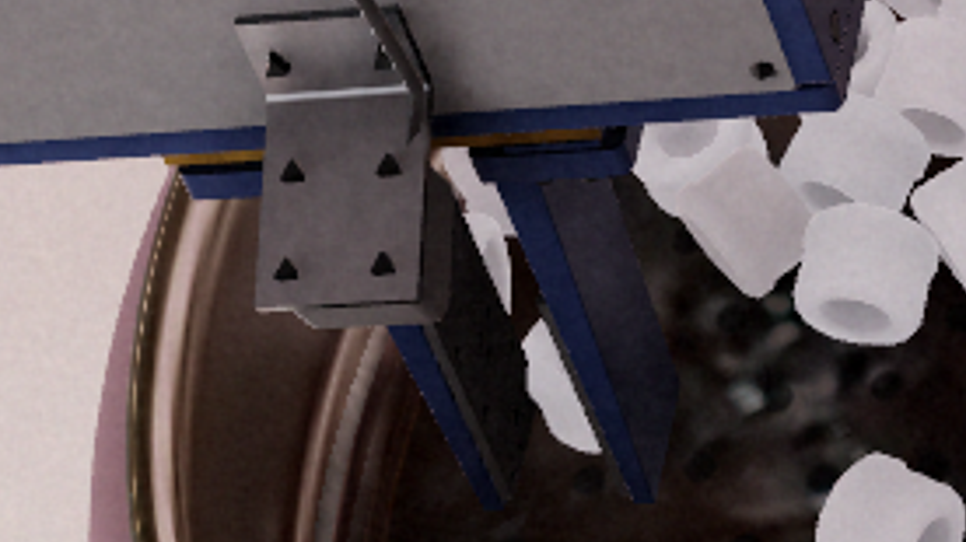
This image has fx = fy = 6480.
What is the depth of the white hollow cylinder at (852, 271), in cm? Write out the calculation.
Actual size ≈ 2.2 cm
Opposite edges: (802, 264), (926, 283)
Size in the image = √((926 − 802)² + (283 − 264)²) = 125 px
Distance from the camera = focal length × actual size ÷ size in the image = 6480 × 2.2 ÷ 125 = 114.0 cm
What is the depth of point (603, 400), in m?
1.074
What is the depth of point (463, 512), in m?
1.150
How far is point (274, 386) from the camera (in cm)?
113.3
